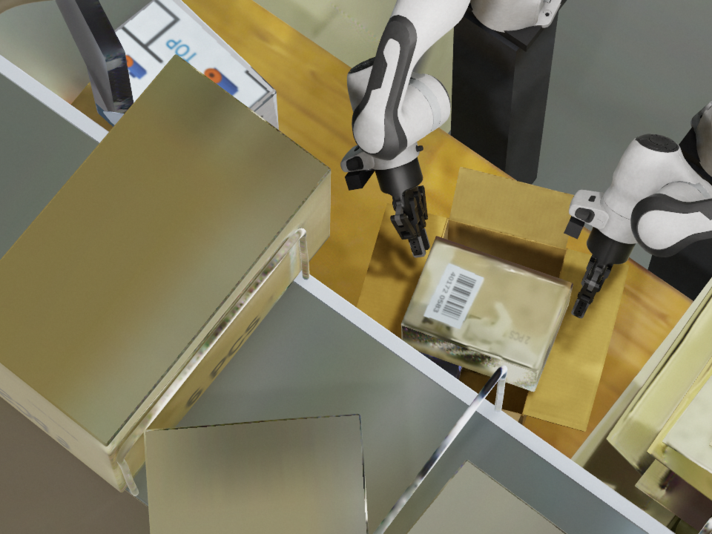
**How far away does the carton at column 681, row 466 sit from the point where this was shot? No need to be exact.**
Approximately 3.7 m

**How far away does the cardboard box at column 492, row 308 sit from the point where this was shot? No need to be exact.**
Approximately 3.7 m

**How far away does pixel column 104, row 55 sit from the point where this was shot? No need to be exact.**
Approximately 3.5 m

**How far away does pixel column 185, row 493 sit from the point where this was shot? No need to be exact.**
Approximately 3.1 m

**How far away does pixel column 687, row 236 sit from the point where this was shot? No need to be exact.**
Approximately 3.5 m

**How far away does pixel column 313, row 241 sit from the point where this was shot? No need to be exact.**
Approximately 3.4 m

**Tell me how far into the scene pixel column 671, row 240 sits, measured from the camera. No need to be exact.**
Approximately 3.5 m

